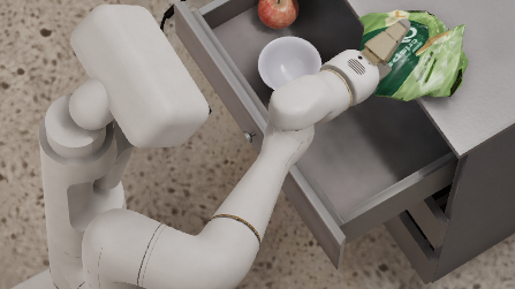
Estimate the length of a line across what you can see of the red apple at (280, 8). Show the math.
Actual size ≈ 7.9 cm
Edge pixels: (258, 8), (298, 8)
Size in pixels = 298 - 258 = 40 px
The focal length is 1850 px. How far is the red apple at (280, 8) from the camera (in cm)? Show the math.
Distance = focal length × actual size / size in pixels = 1850 × 7.9 / 40 = 365.4 cm
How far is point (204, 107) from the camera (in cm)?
280.6
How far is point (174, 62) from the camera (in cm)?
283.1
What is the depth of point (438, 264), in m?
3.855
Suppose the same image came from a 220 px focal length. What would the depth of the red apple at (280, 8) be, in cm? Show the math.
Distance = focal length × actual size / size in pixels = 220 × 7.9 / 40 = 43.5 cm
